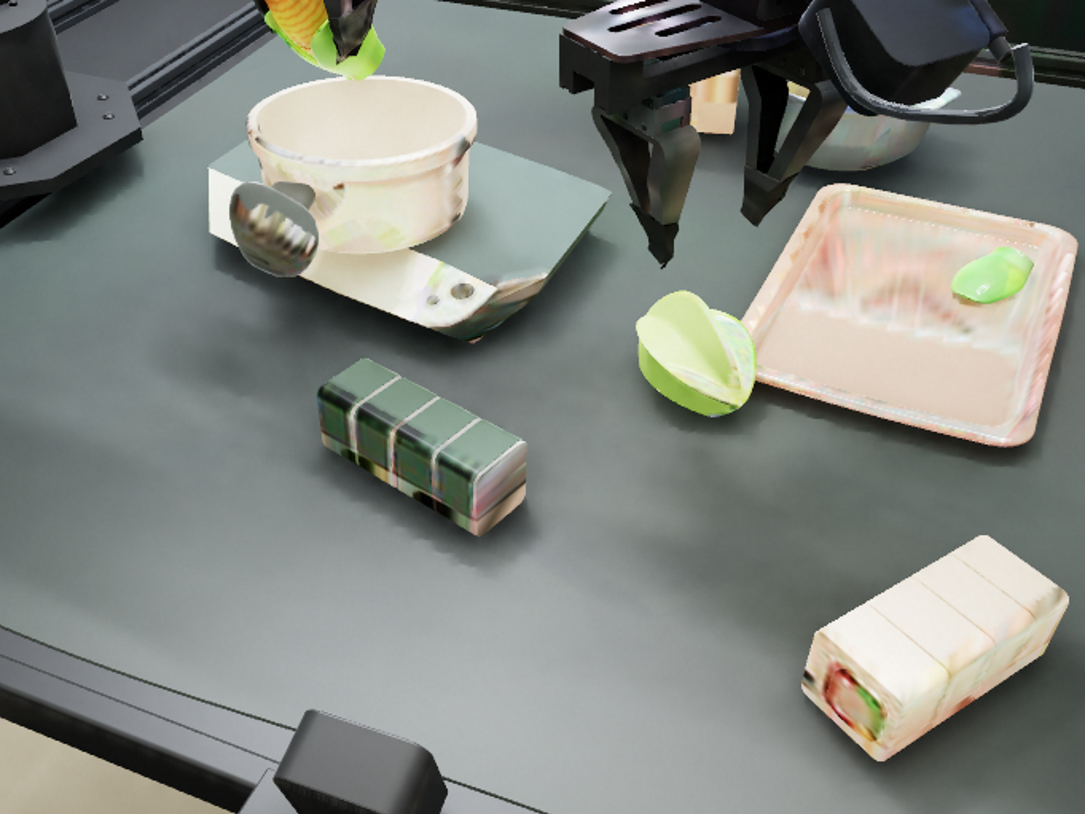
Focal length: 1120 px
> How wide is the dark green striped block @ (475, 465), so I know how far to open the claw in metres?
about 0.046 m
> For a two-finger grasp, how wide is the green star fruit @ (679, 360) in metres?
about 0.068 m
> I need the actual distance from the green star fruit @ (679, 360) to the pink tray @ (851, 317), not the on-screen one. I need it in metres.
about 0.130 m
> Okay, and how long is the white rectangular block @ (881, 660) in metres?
about 0.097 m
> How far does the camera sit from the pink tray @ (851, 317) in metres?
about 0.610 m
